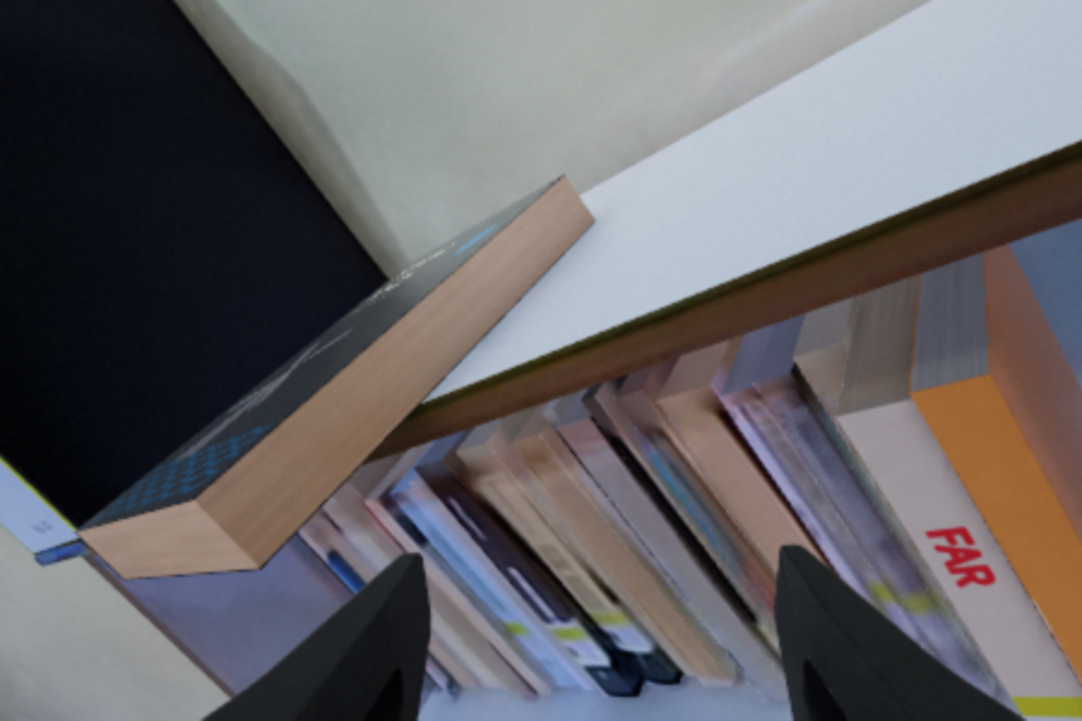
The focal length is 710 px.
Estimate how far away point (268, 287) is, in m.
0.49
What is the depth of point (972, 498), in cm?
23.5
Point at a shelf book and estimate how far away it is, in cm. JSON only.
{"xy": [739, 635], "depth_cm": 39.0}
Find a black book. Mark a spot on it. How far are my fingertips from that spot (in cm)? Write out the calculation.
Where the fingertips would meet: at (602, 582), depth ≈ 10.5 cm
Black book: at (270, 477), depth ≈ 20.5 cm
Ahead = object depth − fingertip depth = 20.5 − 10.5 = 10.0 cm
Right of the fingertips ≈ -9.6 cm
Down from the fingertips ≈ 1.1 cm
Distance = √(ahead² + right² + down²) = √(10.0² + (-9.6)² + 1.1²) = 13.9 cm
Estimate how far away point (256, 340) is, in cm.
46.9
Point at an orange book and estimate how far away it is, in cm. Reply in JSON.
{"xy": [977, 318], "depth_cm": 23.7}
